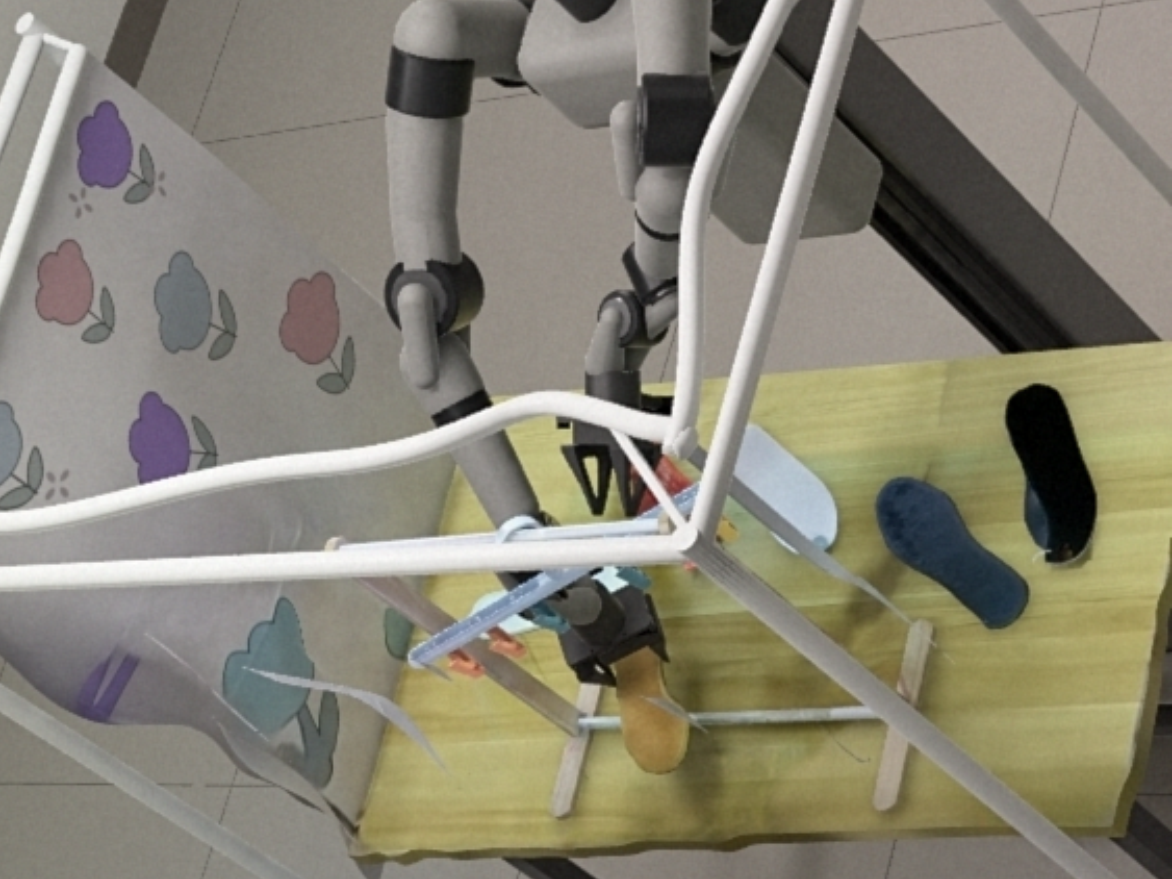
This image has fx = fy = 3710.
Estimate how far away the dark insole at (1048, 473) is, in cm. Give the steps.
Real size ≈ 6.8 cm
Edge pixels: (1024, 478), (1086, 466)
Size in the image = sqrt((1086 - 1024)^2 + (478 - 466)^2) = 63 px
Depth = focal length * real size / size in the image = 3710 * 6.8 / 63 = 400.4 cm
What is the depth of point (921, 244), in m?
4.12
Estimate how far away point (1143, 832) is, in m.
3.72
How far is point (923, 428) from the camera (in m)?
4.00
